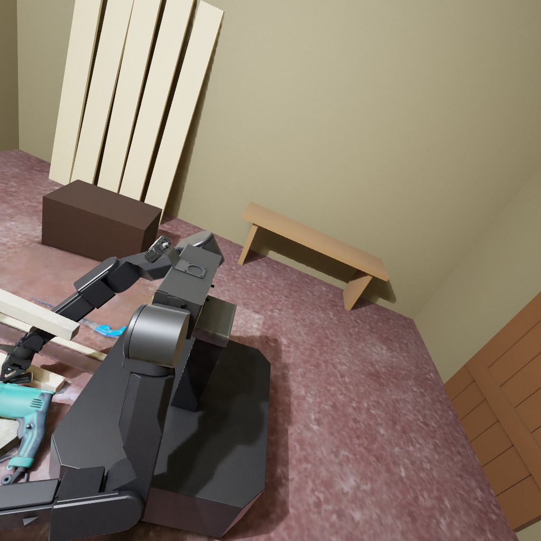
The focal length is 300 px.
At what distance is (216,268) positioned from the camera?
0.86m

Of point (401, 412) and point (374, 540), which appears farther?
point (401, 412)

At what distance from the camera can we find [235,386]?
1.14m

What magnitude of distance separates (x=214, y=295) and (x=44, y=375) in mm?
1006

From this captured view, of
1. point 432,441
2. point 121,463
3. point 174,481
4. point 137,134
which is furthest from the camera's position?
point 137,134

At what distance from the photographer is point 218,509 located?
828 millimetres

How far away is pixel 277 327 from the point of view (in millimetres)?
1936

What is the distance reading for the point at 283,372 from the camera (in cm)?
163.9

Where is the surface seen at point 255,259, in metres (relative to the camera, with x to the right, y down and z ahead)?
(-0.125, -0.098, 2.596)

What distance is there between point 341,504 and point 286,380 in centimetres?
57.2

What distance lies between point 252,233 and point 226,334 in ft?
5.00

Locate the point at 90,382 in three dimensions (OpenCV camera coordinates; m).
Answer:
(-0.564, 0.349, 0.940)

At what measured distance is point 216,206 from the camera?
2566 mm

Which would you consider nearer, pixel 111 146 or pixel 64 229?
pixel 64 229

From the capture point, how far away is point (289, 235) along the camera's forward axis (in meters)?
2.22

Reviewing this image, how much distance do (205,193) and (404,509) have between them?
7.749ft

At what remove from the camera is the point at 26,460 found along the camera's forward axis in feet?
2.90
